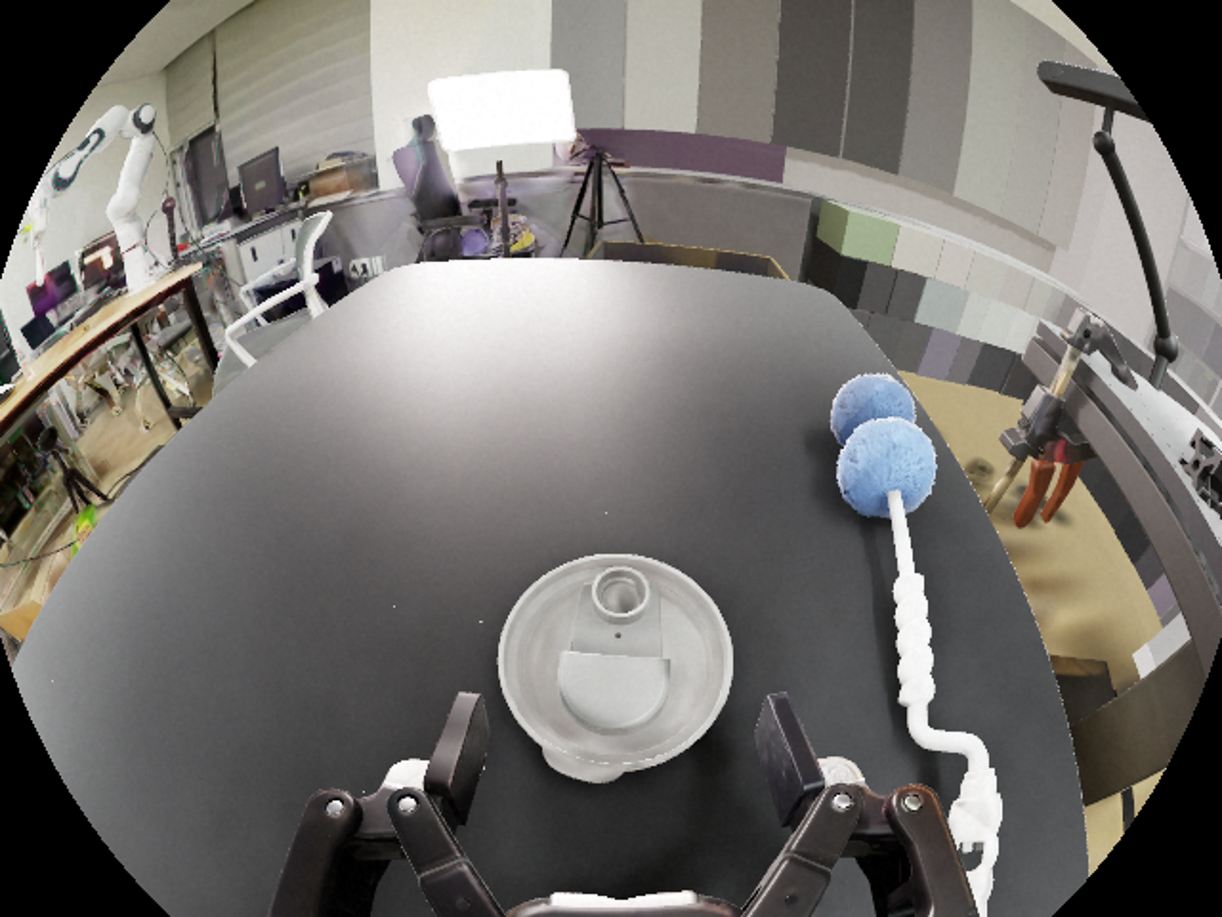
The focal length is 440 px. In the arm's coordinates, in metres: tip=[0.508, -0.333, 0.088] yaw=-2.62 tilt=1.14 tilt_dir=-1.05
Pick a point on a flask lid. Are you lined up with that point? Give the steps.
Flask lid: pixel (613, 644)
Where the gripper would land if it went straight down: (620, 703)
Offset right in the picture ≈ -0.002 m
Offset up in the picture ≈ 0.027 m
Picture right, in the arm's axes = (cos(yaw), sin(yaw)) = (cos(-2.62), sin(-2.62)) = (-0.867, -0.498)
Picture up, in the arm's axes = (-sin(yaw), cos(yaw)) = (0.498, -0.867)
Move = offset right · picture right + offset up · picture up = -0.002 · (-0.867, -0.498) + 0.027 · (0.498, -0.867) = (0.015, -0.022) m
Goal = tip + move = (0.508, -0.333) + (0.015, -0.022) = (0.523, -0.355) m
Distance to move = √(0.015² + (-0.022)²) = 0.027 m
Lined up (within 0.02 m)? 0.027 ≥ 0.02, so no
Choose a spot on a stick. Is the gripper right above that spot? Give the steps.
Stick: pixel (884, 467)
Where the gripper would land if it went straight down: (620, 703)
Offset right in the picture ≈ 0.135 m
Offset up in the picture ≈ 0.096 m
Picture right, in the arm's axes = (cos(yaw), sin(yaw)) = (cos(-2.62), sin(-2.62)) = (-0.867, -0.498)
Picture up, in the arm's axes = (-sin(yaw), cos(yaw)) = (0.498, -0.867)
Move = offset right · picture right + offset up · picture up = 0.135 · (-0.867, -0.498) + 0.096 · (0.498, -0.867) = (-0.069, -0.150) m
Goal = tip + move = (0.508, -0.333) + (-0.069, -0.150) = (0.439, -0.483) m
Distance to move = √((-0.069)² + (-0.150)²) = 0.165 m
Lined up (within 0.02 m)? 0.165 ≥ 0.02, so no
